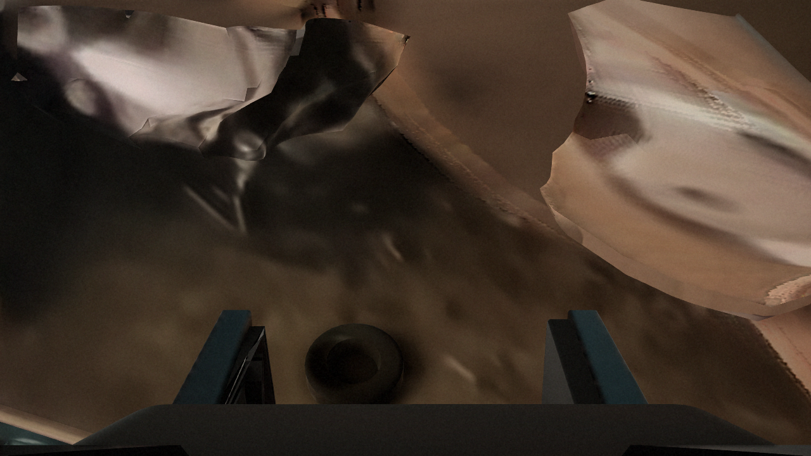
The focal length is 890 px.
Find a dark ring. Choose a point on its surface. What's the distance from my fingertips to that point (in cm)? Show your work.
Where the fingertips would meet: at (409, 377), depth ≈ 12.3 cm
Dark ring: at (360, 368), depth ≈ 25.3 cm
Forward = object depth − fingertip depth = 25.3 − 12.3 = 13.0 cm
Right of the fingertips ≈ -1.3 cm
Down from the fingertips ≈ 1.9 cm
Total distance = √(forward² + right² + down²) = √(13.0² + (-1.3)² + 1.9²) = 13.2 cm
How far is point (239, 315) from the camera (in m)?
0.119
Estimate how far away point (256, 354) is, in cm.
11.1
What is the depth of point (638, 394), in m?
0.101
